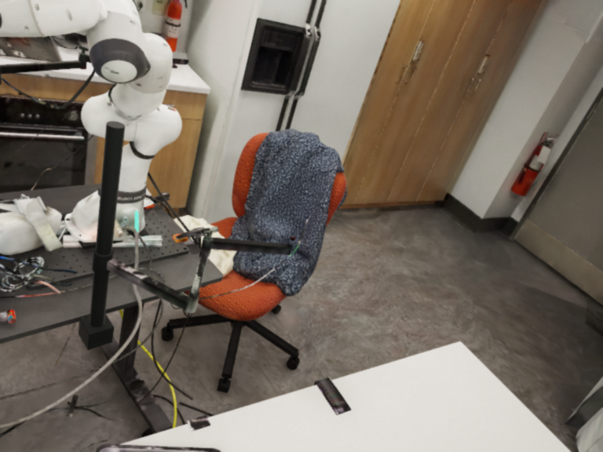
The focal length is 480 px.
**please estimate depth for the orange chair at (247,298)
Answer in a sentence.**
From the viewpoint of this photo, the orange chair at (247,298) is 5.9 ft away.

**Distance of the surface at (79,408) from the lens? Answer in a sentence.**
The z-distance from the camera to the surface at (79,408) is 5.8 ft.

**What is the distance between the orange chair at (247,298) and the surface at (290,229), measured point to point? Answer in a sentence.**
The Euclidean distance from the orange chair at (247,298) to the surface at (290,229) measures 1.1 ft.

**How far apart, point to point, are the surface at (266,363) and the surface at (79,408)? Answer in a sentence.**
The real-world distance between the surface at (266,363) and the surface at (79,408) is approximately 2.6 ft.

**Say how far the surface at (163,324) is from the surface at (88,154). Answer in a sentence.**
The real-world distance between the surface at (163,324) and the surface at (88,154) is approximately 3.0 ft.

